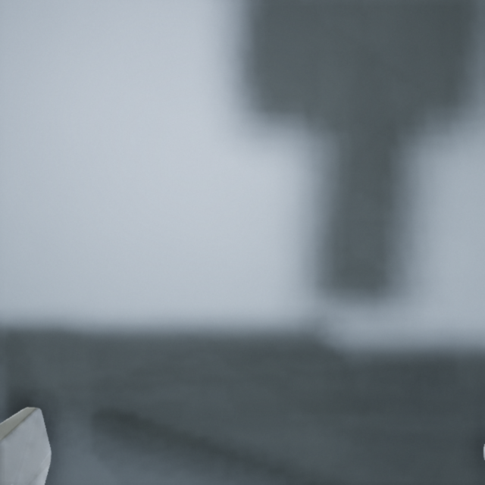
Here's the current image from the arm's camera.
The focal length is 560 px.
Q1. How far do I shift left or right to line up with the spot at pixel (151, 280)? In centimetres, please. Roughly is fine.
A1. Should be 2 cm to the left.

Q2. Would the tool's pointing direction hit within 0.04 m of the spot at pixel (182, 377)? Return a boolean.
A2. True

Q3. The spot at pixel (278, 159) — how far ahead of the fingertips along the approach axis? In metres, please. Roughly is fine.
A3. About 0.02 m along the axis.

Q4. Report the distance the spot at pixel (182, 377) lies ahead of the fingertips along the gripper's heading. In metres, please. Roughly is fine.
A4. Close to 0.01 m.

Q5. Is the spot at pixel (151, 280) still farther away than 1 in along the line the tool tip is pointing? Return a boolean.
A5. False

